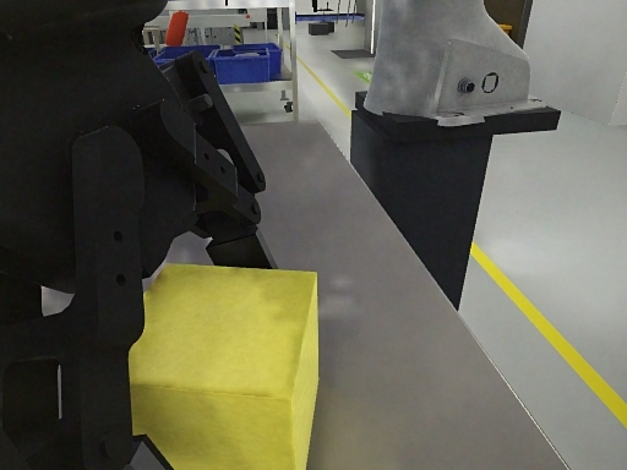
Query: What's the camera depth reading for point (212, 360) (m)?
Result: 0.121 meters
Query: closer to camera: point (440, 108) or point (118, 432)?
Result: Point (118, 432)
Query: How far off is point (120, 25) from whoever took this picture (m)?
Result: 0.101 meters
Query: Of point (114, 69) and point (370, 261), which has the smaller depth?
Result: Point (114, 69)
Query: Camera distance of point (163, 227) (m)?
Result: 0.111 meters
